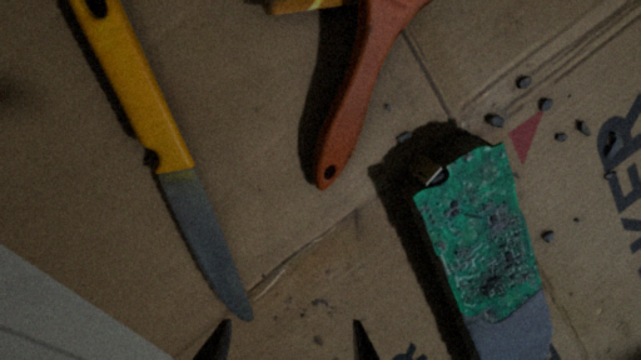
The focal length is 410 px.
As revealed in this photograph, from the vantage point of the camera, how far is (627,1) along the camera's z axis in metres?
0.28

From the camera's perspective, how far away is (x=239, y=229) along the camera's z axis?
0.876ft

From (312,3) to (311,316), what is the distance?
8.68 inches

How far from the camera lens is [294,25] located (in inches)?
8.92

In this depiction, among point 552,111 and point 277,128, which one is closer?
point 277,128

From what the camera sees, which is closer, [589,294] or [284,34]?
[284,34]

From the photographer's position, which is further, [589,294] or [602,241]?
[589,294]

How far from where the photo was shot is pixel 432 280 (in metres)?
0.33

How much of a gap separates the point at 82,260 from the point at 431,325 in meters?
0.27

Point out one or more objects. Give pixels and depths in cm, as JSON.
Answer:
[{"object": "orange handled paint brush", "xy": [384, 23], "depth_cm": 21.4}, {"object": "green circuit board block", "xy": [497, 243], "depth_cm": 29.5}, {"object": "yellow handled knife", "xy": [204, 234], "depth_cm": 25.5}]

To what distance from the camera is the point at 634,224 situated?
37.8 centimetres

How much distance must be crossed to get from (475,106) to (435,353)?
0.23 meters

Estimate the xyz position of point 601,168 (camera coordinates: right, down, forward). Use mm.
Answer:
(230, -10, 337)

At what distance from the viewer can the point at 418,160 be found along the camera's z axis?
10.93 inches

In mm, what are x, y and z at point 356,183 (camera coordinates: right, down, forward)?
(24, 2, 278)

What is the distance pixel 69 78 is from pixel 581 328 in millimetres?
490

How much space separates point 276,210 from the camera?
26.9 cm

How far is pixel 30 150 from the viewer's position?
0.704ft
